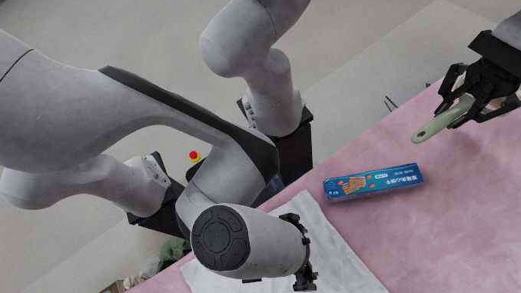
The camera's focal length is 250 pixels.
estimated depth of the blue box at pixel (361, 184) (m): 0.609
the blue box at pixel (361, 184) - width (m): 0.062
